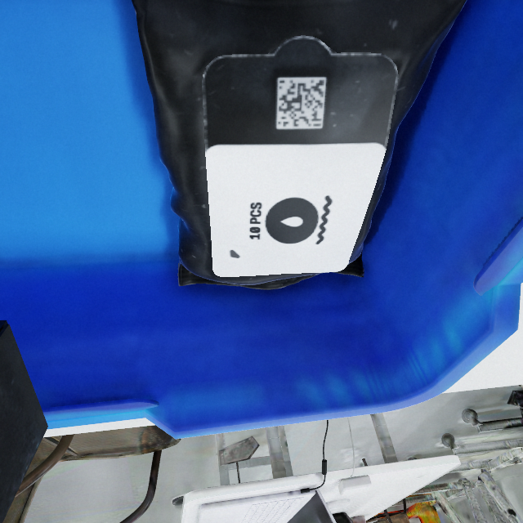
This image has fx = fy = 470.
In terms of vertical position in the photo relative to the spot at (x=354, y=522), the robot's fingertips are further up.
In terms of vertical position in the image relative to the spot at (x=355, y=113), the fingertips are further down.
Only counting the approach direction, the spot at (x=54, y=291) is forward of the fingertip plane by 8.5 cm.
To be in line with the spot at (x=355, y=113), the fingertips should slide 2.2 cm to the right.
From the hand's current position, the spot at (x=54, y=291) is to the left.
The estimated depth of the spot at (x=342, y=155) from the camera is 14.1 cm.
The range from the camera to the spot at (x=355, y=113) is 13.2 cm.
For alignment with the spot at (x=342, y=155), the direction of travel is right.
